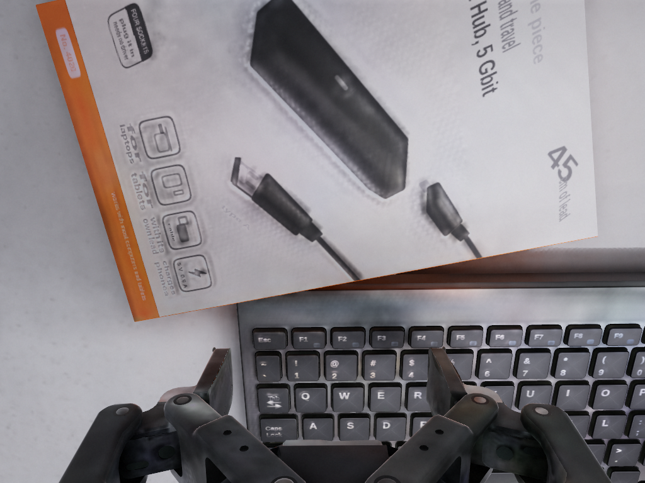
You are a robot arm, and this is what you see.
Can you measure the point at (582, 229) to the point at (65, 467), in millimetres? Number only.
293

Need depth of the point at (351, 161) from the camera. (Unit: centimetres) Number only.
18.3

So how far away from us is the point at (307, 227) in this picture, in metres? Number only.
0.189

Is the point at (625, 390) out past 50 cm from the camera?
No

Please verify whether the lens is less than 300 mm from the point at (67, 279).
Yes

